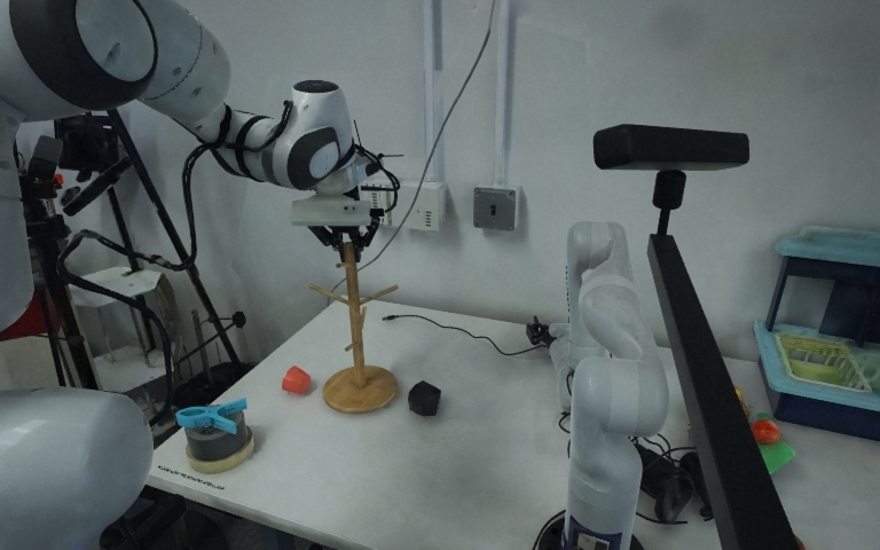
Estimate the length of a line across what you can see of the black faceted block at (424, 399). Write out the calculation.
True size ≈ 7.1 cm
Edges: (409, 391), (439, 407)
Apparent size = √((439 − 409)² + (407 − 391)²) = 34 px
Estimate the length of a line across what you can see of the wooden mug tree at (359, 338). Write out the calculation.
True size ≈ 35.9 cm
Edges: (347, 242), (369, 412)
Apparent size = √((369 − 347)² + (412 − 242)²) = 171 px
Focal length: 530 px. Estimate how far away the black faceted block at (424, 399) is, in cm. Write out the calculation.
Distance = focal length × true size ÷ apparent size = 530 × 7.1 ÷ 34 = 110.7 cm
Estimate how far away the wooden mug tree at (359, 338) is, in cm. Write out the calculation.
Distance = focal length × true size ÷ apparent size = 530 × 35.9 ÷ 171 = 111.3 cm
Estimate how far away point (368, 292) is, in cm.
160.1
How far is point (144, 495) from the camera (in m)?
1.751
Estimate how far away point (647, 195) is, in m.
1.228
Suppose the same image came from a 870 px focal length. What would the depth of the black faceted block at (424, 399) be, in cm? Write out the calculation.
Distance = focal length × true size ÷ apparent size = 870 × 7.1 ÷ 34 = 181.7 cm
